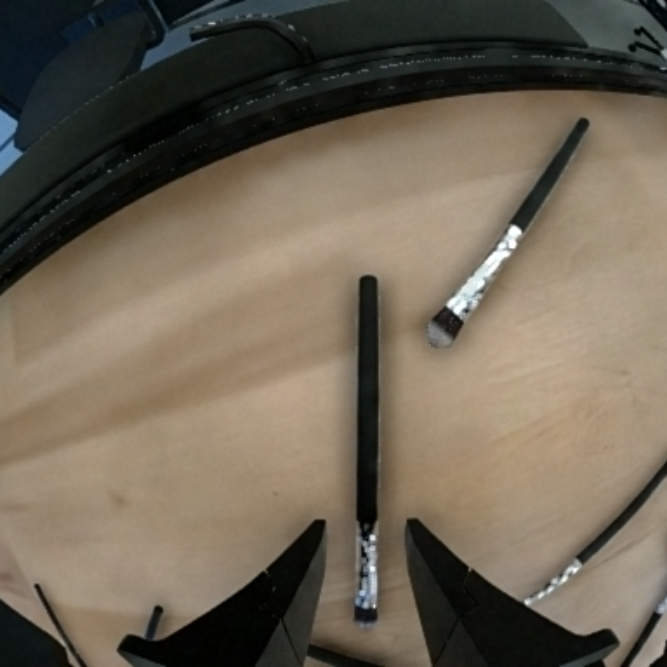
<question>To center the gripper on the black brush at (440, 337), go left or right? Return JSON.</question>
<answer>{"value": "right"}</answer>
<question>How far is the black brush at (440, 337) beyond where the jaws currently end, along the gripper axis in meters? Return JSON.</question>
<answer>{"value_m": 0.021}</answer>
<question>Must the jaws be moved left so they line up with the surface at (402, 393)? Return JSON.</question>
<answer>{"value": false}</answer>
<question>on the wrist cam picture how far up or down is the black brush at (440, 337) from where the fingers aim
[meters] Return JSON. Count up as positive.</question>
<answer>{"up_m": 0.062}</answer>
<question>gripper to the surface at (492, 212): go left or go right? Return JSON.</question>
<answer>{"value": "right"}</answer>
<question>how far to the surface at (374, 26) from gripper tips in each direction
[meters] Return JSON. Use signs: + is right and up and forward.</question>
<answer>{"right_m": 0.004, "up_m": 0.186, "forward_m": 0.047}</answer>
